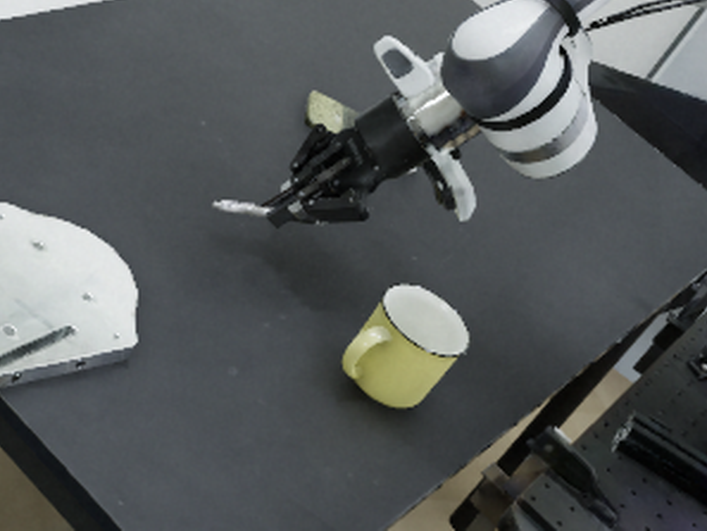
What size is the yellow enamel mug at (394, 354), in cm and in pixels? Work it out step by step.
True span ~ 12.2 cm
Endpoints: (362, 390), (444, 300)
Span in the image = sqrt((444 - 362)**2 + (390 - 300)**2) = 122 px
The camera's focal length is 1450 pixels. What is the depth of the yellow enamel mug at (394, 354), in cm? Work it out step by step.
Depth = focal length * true span / span in the image = 1450 * 12.2 / 122 = 145.0 cm
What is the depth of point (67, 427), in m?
1.19
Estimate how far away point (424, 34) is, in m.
2.10
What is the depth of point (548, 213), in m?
1.85
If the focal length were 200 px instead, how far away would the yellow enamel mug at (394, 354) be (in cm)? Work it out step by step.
Depth = focal length * true span / span in the image = 200 * 12.2 / 122 = 20.0 cm
